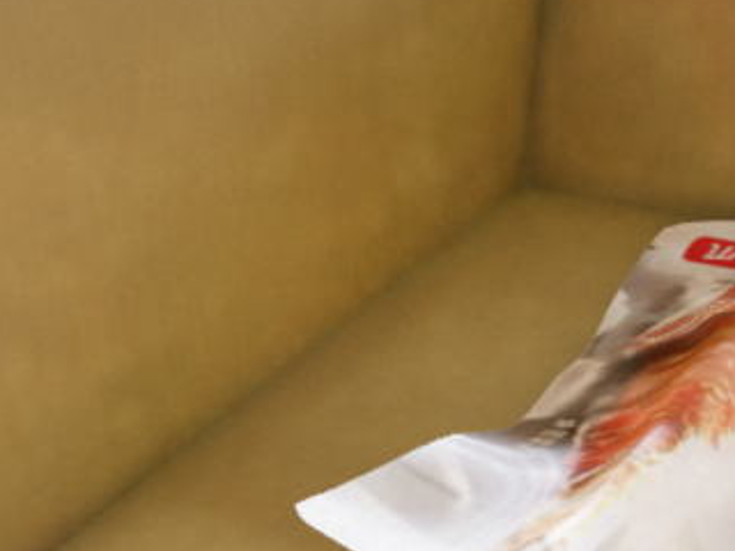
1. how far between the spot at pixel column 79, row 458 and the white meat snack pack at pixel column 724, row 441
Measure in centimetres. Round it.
10
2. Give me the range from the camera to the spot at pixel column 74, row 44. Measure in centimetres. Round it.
15
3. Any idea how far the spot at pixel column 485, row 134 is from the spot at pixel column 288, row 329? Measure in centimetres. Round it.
8
